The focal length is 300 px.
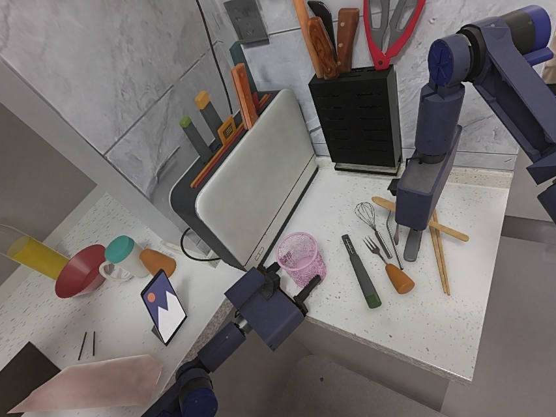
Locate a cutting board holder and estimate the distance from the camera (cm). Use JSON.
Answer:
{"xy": [278, 173], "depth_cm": 67.6}

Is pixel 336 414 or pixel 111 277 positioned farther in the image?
pixel 336 414

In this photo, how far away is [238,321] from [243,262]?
12.3cm

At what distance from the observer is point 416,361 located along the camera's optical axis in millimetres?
486

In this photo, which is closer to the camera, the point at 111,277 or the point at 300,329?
the point at 111,277

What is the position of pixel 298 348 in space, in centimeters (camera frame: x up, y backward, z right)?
(-56.4, -118.9, 8.0)

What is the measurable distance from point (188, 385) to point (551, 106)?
58.1cm

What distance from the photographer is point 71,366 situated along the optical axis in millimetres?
677

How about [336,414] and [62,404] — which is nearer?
[62,404]

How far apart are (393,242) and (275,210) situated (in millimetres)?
266

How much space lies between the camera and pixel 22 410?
64.6 centimetres

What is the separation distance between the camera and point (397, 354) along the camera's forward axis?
20.09 inches

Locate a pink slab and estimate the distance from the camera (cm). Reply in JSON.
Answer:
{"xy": [139, 386], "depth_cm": 57.3}

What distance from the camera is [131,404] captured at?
57.5 centimetres

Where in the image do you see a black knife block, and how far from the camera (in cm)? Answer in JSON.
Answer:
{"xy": [386, 158], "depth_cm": 64.0}

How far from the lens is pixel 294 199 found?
0.753m

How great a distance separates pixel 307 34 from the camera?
0.516 metres

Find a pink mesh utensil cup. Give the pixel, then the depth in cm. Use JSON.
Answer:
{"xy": [304, 263], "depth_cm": 66.1}

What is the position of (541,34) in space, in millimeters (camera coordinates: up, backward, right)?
(172, -293, 260)

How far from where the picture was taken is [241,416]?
0.918m

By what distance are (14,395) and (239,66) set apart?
0.930 metres
